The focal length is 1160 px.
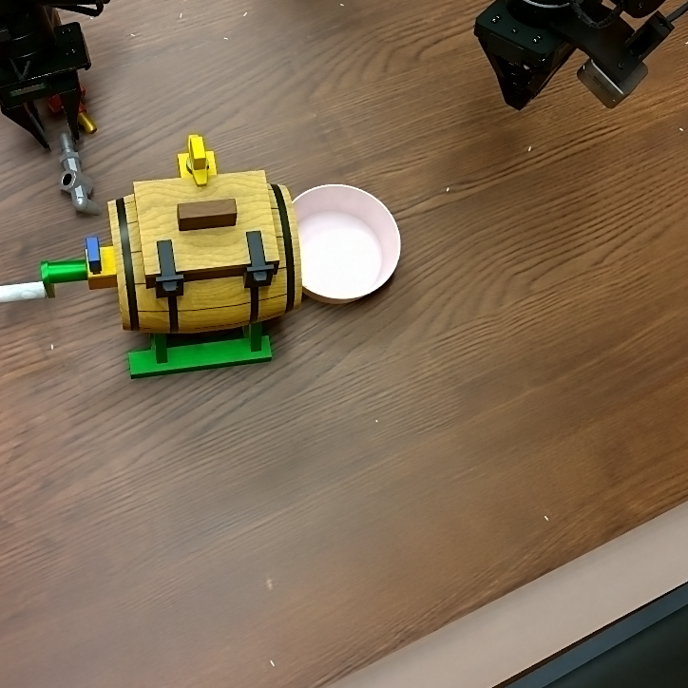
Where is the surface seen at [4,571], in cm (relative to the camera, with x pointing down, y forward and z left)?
(19.7, 101.6, 29.4)

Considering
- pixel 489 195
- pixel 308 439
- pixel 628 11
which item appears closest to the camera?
pixel 628 11

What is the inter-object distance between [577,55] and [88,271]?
24.28 inches

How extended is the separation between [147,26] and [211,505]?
1.671ft

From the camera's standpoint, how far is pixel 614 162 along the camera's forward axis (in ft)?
4.054

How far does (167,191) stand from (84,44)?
205 millimetres

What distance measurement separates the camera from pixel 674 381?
3.815ft

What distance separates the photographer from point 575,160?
1.230 metres

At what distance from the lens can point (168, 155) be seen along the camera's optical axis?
45.85 inches

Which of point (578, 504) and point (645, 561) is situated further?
point (578, 504)

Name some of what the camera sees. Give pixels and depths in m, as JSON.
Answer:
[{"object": "tap", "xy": [83, 187], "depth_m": 1.116}, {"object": "hatch lid", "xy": [236, 230], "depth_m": 0.940}, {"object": "churn", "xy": [154, 305], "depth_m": 0.955}, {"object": "crank", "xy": [56, 270], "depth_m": 0.979}]

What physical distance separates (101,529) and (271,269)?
0.972 feet

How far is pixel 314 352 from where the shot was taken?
3.673 ft

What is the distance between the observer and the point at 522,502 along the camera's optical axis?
110.0 cm

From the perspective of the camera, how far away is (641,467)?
112.9 cm

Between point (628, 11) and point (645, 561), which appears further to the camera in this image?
point (628, 11)

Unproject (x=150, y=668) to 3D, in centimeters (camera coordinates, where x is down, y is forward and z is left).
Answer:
(27.9, 100.7, 16.6)

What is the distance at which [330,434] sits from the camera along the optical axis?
109.5cm
